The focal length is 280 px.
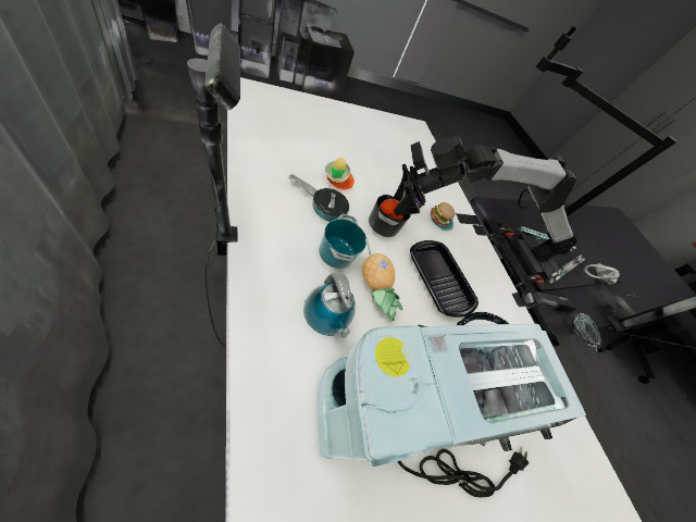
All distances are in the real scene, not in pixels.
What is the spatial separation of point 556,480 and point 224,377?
1152mm

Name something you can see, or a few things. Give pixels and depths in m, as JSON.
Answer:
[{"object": "oven tray", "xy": [444, 289], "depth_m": 0.843}, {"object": "cookware", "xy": [336, 199], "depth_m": 0.844}, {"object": "teal pot", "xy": [343, 230], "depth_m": 0.780}, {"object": "light blue toaster oven", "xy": [496, 364], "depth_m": 0.687}, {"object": "orange plush toy", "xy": [377, 280], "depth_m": 0.706}, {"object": "kettle", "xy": [327, 319], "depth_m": 0.608}]

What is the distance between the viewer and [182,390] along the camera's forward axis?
3.698 ft

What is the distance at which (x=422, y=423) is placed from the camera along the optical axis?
407 millimetres

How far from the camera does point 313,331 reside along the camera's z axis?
2.110ft

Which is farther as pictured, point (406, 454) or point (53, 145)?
point (53, 145)

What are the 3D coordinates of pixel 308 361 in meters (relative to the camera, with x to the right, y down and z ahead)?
(-0.085, 0.217, 0.604)

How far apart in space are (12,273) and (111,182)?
971 mm

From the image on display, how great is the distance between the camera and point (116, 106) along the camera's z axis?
1.57 metres

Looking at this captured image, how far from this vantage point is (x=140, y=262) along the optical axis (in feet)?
4.37

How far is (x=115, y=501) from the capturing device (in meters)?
0.92

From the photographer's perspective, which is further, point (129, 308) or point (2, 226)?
point (129, 308)

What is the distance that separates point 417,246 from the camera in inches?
33.98

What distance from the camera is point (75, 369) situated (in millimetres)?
871

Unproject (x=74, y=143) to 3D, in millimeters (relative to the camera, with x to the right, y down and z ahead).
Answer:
(-1080, -466, 1107)

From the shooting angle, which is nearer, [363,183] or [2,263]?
[2,263]

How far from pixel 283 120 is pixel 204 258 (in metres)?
0.83

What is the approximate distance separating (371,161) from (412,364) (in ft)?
2.72
